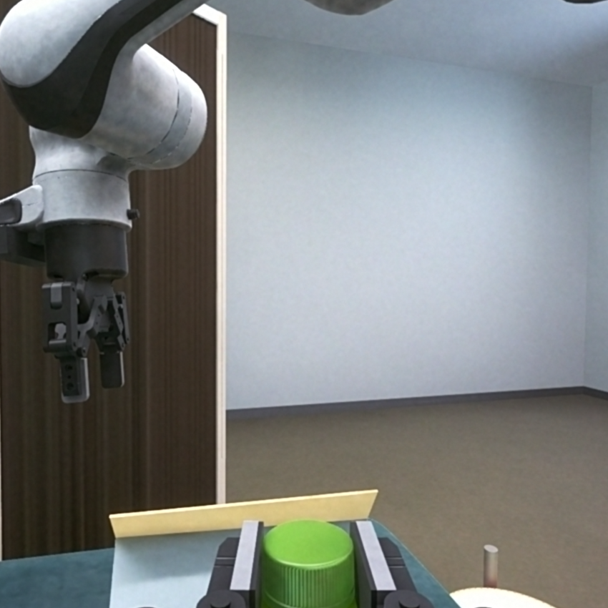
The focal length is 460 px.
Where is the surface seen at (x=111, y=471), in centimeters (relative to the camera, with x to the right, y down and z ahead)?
(-41.0, 35.4, 95.8)

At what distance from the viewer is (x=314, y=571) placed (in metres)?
0.14

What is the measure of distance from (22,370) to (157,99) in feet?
2.21

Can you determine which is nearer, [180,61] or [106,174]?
[106,174]

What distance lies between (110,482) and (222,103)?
92.0 centimetres

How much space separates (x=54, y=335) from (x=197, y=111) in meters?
0.24

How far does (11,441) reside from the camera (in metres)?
0.81

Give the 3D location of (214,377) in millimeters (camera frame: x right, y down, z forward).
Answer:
(-226, 186, 1152)

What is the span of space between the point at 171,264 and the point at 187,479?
520mm

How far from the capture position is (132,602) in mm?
317

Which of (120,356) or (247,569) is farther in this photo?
(120,356)

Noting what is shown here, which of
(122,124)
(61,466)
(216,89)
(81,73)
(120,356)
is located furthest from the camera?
(216,89)

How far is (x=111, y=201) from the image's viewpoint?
1.404 feet

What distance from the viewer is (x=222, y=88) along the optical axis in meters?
1.13

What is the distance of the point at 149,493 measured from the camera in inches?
40.45

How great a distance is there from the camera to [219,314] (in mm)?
1147

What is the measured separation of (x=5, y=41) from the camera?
1.000 ft

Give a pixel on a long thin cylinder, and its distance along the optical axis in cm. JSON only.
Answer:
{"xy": [488, 566], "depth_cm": 84.6}
